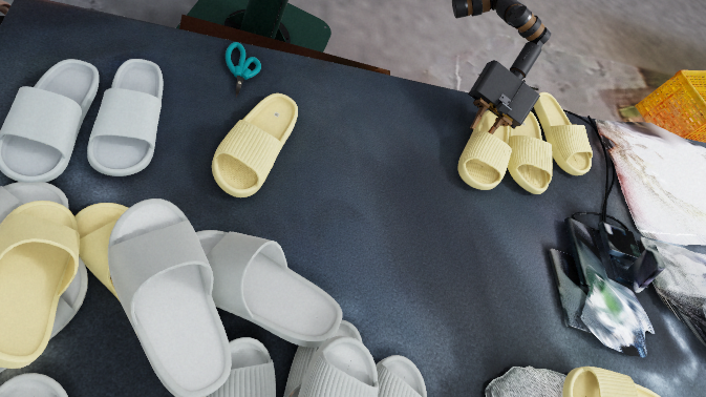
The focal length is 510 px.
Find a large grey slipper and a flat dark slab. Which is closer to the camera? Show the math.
Large grey slipper: pixel (144, 242), depth ≈ 70.3 cm
Flat dark slab: pixel (569, 277), depth ≈ 108.9 cm
Compare the depths: 70.3 < 108.9
Answer: large grey slipper
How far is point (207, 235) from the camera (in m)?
0.844
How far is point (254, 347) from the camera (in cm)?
76.4
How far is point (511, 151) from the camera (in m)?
1.177
